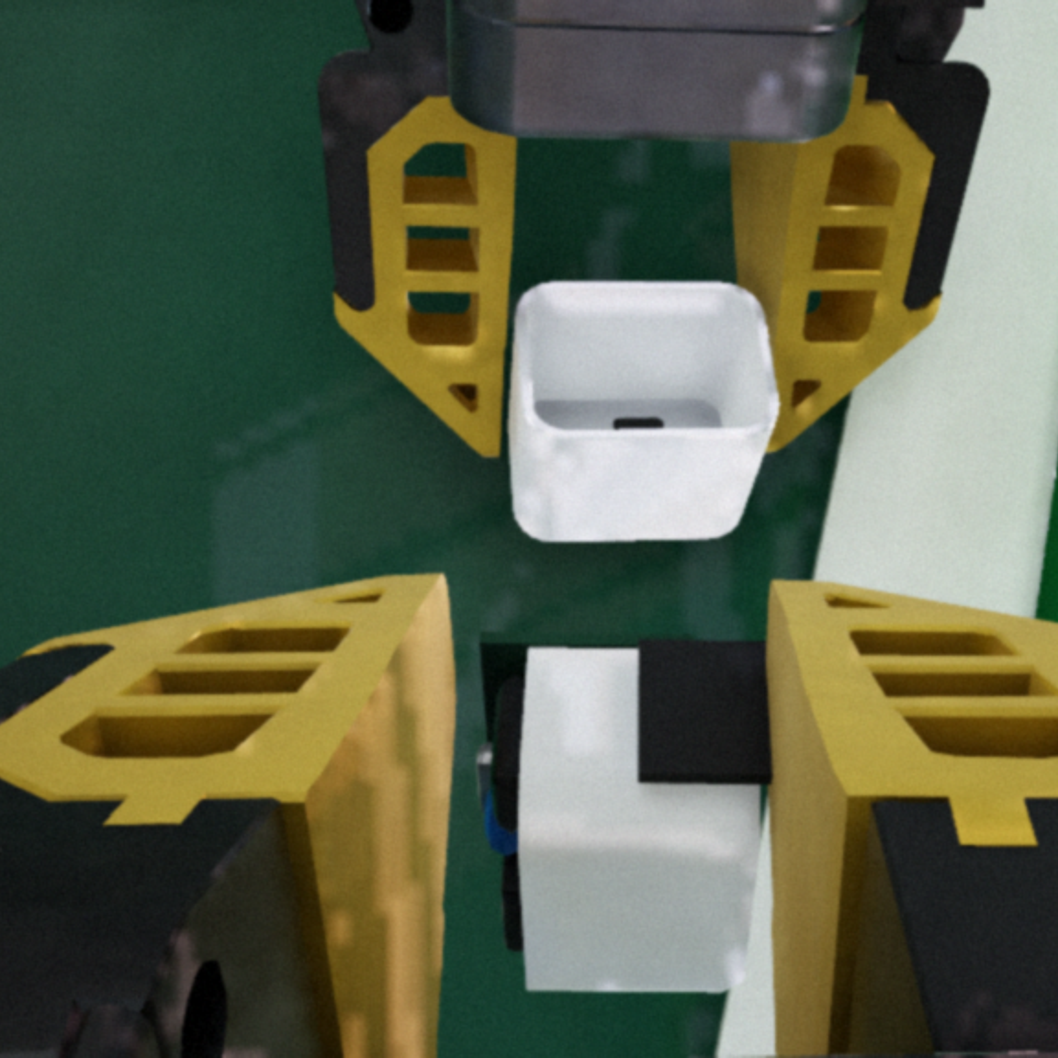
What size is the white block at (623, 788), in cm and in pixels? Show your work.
Actual size ≈ 3.4 cm
Edge pixels: (621, 991), (626, 634)
Size in pixels = √((626 - 621)² + (991 - 634)²) = 357 px
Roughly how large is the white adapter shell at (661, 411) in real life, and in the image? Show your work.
Actual size ≈ 4.1 cm
Edge pixels: (509, 411), (778, 411)
Size in pixels = 778 - 509 = 269 px
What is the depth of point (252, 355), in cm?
29.5
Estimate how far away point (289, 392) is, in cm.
29.3
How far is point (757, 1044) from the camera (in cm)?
25.6
